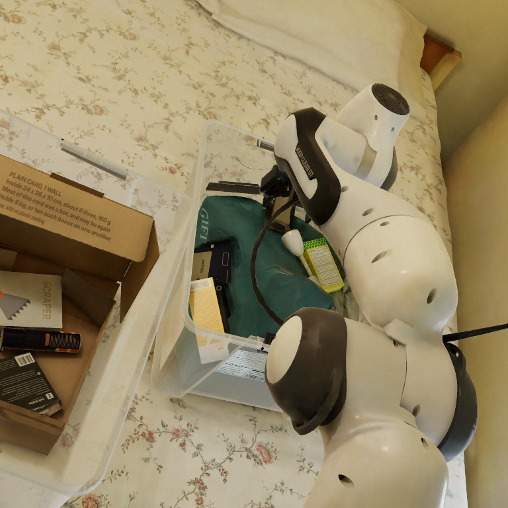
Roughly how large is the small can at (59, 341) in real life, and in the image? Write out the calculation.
Physical span ~ 9.2 cm
Edges: (24, 339), (80, 343)
Apparent span = sqrt((80 - 24)**2 + (343 - 339)**2) = 56 px
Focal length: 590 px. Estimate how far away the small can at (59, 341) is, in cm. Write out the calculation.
Distance from the camera = focal length * physical span / apparent span = 590 * 9.2 / 56 = 96.9 cm
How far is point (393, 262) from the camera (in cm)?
56.7
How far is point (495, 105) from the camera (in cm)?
260.4
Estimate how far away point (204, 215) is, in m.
1.14
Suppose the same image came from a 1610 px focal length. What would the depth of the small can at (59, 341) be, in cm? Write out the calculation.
Distance from the camera = focal length * physical span / apparent span = 1610 * 9.2 / 56 = 264.5 cm
